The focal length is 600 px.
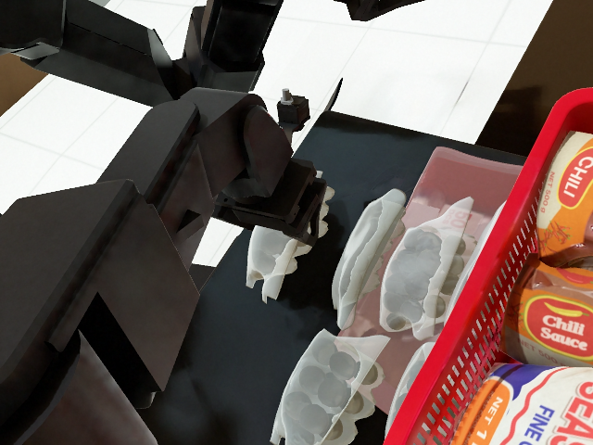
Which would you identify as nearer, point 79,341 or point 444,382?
point 79,341

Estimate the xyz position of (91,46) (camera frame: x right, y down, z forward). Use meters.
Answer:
(-0.233, -0.199, 0.680)

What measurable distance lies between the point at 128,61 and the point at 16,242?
0.471m

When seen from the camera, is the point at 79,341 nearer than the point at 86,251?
Yes

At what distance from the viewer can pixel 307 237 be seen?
60.4cm

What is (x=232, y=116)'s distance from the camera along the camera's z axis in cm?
47.7

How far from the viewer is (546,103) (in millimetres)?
813

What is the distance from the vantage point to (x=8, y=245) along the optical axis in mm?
304

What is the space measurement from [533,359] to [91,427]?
0.373 metres

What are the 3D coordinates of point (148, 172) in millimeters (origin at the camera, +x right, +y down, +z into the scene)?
(-95, -32, 384)

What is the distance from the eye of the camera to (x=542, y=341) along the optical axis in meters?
0.479

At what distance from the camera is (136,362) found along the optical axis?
0.306 metres

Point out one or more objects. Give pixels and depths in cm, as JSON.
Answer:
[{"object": "red basket", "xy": [460, 325], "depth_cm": 46.6}, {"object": "filled bag", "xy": [344, 362], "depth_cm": 53.6}]

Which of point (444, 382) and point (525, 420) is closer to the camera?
point (525, 420)

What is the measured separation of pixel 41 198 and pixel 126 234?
0.221 feet

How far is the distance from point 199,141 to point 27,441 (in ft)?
0.886

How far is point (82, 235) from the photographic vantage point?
290mm

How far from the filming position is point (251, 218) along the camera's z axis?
1.899 ft
